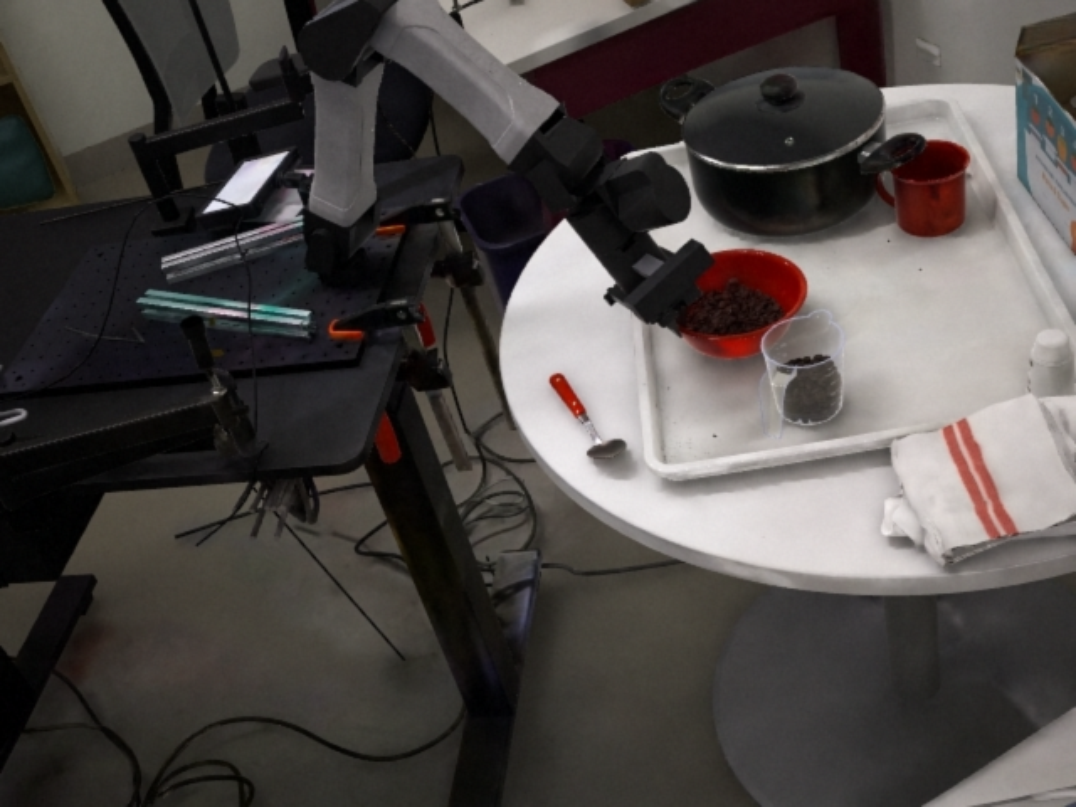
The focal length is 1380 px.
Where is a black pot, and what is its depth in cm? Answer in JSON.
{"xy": [792, 216], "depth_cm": 162.5}
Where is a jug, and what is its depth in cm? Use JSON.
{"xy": [804, 389], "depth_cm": 136.1}
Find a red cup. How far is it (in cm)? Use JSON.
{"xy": [928, 189], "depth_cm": 156.1}
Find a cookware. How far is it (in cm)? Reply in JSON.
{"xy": [755, 128], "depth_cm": 163.3}
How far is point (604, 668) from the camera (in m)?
2.20
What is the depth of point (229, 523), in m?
2.67
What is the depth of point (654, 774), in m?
2.02
